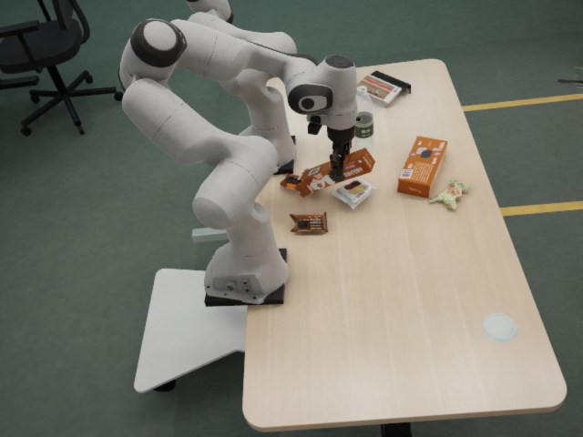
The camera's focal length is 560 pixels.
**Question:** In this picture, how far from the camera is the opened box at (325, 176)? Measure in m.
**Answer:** 1.6

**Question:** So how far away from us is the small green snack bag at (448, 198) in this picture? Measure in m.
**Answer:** 1.6

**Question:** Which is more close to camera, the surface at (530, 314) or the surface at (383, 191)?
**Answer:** surface at (530, 314)

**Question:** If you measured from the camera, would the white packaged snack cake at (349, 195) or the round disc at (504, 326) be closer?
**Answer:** round disc

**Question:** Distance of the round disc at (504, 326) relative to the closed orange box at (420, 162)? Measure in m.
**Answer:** 0.6

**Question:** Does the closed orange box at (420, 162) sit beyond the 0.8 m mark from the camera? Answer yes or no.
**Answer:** yes

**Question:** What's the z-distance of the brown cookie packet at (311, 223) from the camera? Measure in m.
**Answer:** 1.6

